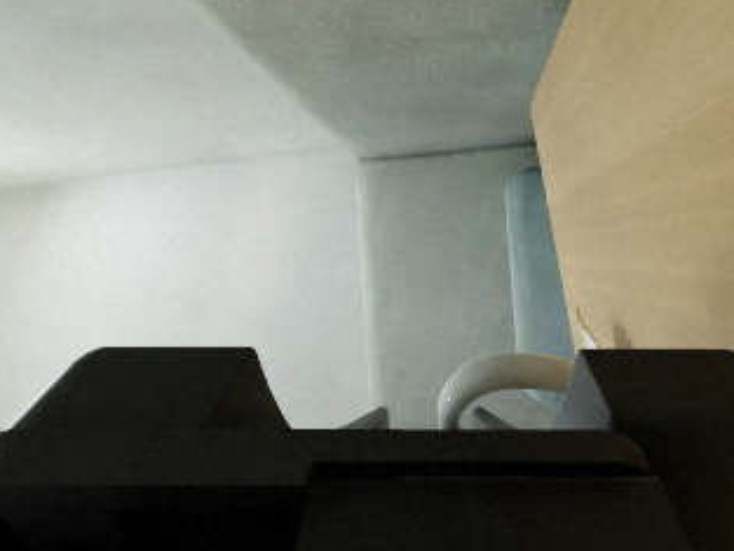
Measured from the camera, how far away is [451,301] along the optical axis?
1044 millimetres

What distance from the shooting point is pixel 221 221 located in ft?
4.092

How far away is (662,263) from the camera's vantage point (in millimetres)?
194

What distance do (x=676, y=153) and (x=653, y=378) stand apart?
0.523 ft

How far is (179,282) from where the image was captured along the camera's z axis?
1.280 metres

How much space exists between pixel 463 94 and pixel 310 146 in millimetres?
543

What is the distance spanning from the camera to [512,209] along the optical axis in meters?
0.912

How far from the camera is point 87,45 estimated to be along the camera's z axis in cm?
60.2

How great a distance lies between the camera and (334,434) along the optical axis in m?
0.044

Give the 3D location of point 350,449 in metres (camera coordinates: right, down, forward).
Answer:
(0.000, 0.013, 0.043)

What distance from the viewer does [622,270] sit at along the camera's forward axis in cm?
25.2

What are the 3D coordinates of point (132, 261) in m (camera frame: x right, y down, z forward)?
(-0.563, -0.074, 1.307)
